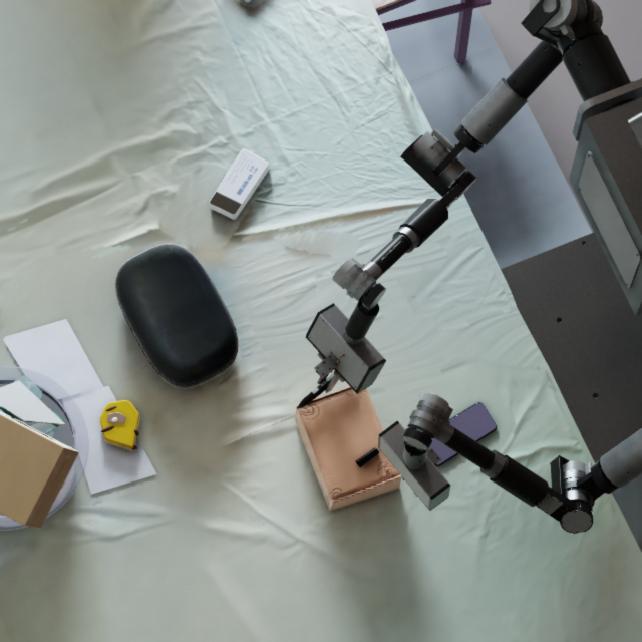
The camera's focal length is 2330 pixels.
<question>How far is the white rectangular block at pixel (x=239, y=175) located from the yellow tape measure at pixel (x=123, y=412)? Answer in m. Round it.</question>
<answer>0.6 meters</answer>
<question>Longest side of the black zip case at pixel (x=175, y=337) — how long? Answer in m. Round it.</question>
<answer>0.3 meters</answer>
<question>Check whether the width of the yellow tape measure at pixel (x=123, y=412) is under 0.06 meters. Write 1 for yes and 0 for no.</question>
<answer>0</answer>
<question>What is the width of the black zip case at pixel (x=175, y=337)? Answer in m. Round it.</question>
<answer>0.2 meters</answer>
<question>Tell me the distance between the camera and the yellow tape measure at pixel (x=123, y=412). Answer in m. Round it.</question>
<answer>4.6 meters</answer>
